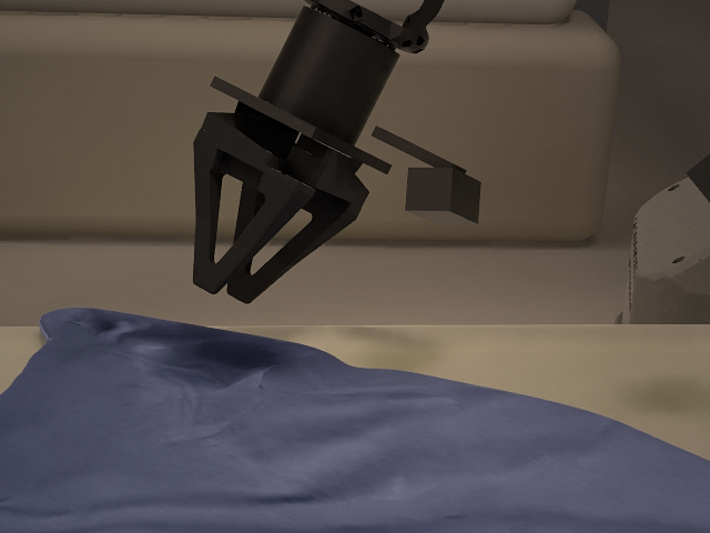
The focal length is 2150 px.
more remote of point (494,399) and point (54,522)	point (494,399)
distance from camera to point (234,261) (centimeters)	110
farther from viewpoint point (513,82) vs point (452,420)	point (513,82)
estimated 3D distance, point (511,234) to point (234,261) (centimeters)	172
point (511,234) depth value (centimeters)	281
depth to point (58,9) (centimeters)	267
